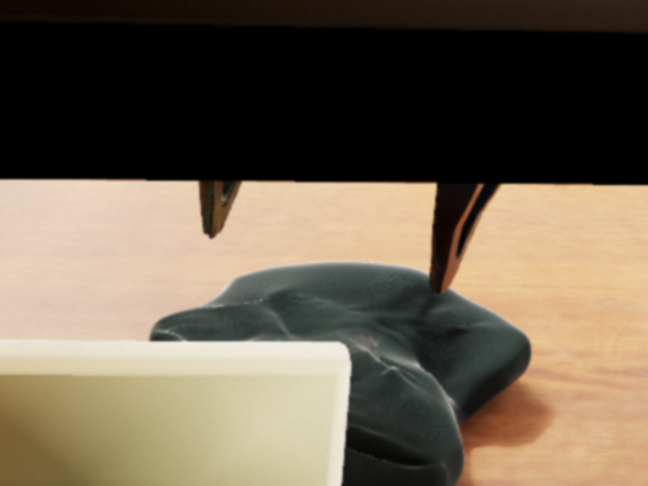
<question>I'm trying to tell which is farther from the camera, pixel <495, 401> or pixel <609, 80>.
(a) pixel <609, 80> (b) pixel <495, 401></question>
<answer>b</answer>
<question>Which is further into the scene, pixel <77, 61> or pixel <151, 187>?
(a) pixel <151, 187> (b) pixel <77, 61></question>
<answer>a</answer>
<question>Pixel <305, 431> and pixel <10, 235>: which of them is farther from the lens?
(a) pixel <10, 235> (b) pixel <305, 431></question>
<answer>a</answer>
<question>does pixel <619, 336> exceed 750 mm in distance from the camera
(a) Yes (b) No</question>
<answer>a</answer>
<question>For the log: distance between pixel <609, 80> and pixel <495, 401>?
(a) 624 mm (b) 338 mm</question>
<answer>a</answer>
